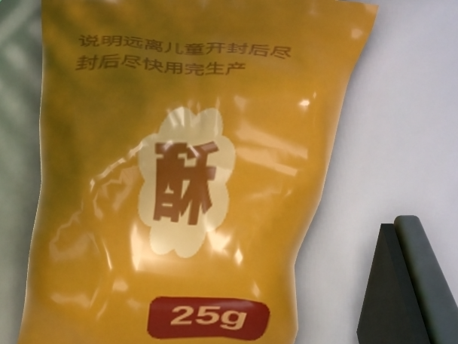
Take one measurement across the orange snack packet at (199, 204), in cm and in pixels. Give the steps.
True size ~ 5.1 cm
Edges: (40, 188), (314, 216)
Size in pixels = sqrt((314 - 40)**2 + (216 - 188)**2) = 275 px
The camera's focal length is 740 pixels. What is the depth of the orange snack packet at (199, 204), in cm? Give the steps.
Depth = focal length * true size / size in pixels = 740 * 5.1 / 275 = 13.7 cm
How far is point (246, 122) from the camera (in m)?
0.136
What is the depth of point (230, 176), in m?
0.134
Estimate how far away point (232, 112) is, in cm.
13.6
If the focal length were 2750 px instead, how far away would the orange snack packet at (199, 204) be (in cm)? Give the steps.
Depth = focal length * true size / size in pixels = 2750 * 5.1 / 275 = 51.0 cm
